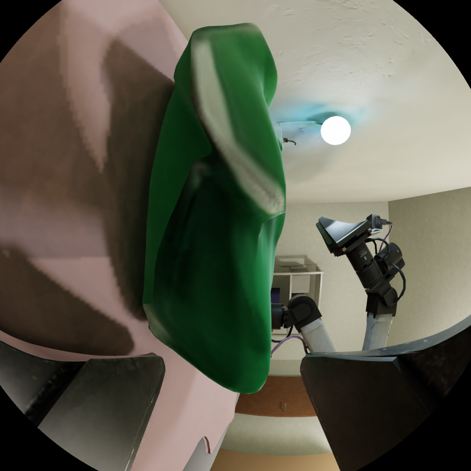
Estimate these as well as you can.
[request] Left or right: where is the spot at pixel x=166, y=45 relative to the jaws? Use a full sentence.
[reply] Relative to my fingers, the spot at pixel x=166, y=45 is on my left.
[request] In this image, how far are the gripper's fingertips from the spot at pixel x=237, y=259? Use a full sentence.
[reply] The distance from the fingertips to the spot at pixel x=237, y=259 is 4.6 cm.
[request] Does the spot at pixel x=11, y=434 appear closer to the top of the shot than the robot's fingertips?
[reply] No.
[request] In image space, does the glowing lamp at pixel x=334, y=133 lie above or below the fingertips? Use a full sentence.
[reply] In the photo, the glowing lamp at pixel x=334, y=133 is above the fingertips.
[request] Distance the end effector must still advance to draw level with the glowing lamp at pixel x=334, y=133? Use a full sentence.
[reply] The axial distance from the jaws to the glowing lamp is 29.7 cm.
